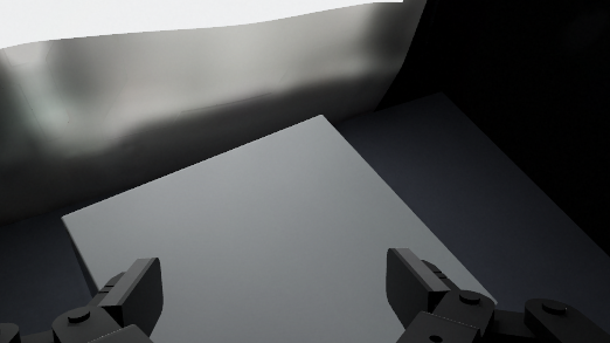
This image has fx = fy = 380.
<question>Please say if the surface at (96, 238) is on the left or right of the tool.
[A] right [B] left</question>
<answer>B</answer>
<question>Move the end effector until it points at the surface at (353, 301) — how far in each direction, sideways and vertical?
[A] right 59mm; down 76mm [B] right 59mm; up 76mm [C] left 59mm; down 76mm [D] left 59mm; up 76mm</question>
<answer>A</answer>
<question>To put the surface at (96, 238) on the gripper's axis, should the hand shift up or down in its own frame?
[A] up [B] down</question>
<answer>B</answer>
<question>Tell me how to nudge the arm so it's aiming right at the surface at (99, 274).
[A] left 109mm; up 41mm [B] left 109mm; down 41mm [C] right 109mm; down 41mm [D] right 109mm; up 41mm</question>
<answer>B</answer>
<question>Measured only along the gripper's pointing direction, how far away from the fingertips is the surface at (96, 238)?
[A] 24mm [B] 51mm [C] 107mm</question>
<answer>C</answer>
